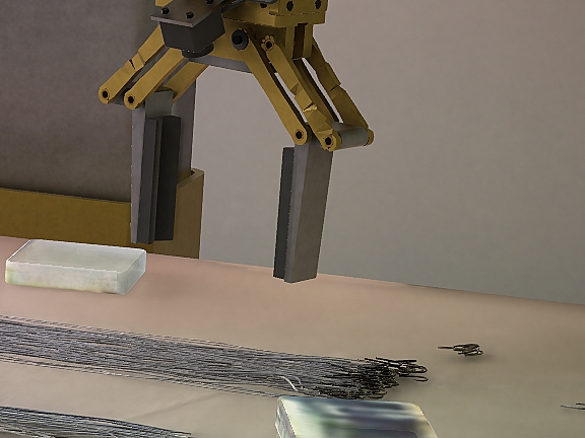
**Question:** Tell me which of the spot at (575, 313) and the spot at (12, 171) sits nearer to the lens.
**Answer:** The spot at (575, 313).

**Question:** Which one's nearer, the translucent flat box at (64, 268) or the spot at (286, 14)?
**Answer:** The spot at (286, 14).

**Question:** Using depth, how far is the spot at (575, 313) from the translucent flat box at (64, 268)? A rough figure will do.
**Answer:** 0.3 metres.

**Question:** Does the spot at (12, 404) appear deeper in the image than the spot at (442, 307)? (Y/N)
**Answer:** N.

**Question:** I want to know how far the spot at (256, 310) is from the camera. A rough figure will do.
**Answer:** 1.4 metres.

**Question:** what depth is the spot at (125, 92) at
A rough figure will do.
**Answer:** 1.3 metres.

